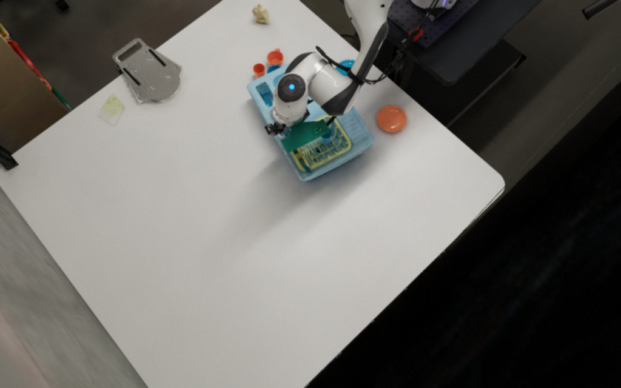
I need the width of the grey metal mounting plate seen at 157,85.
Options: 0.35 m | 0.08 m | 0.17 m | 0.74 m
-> 0.17 m
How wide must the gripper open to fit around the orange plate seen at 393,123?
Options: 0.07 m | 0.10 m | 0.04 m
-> 0.10 m
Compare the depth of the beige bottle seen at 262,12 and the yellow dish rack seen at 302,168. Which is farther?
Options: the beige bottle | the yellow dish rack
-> the beige bottle
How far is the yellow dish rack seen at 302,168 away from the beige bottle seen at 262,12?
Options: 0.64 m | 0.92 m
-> 0.64 m
